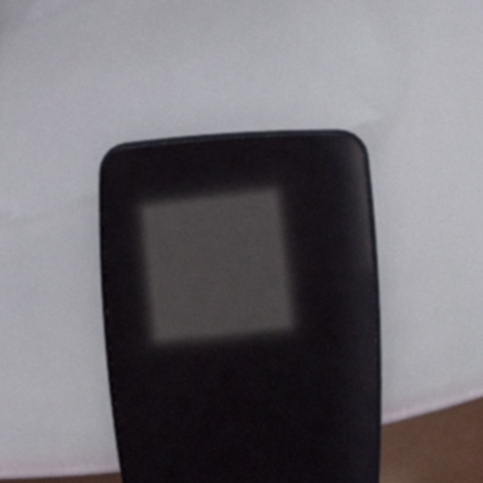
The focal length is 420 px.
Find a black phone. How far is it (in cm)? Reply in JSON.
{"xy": [281, 374], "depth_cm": 10.3}
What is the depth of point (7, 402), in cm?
14.5
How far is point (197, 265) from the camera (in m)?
0.103
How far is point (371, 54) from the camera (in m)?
0.142
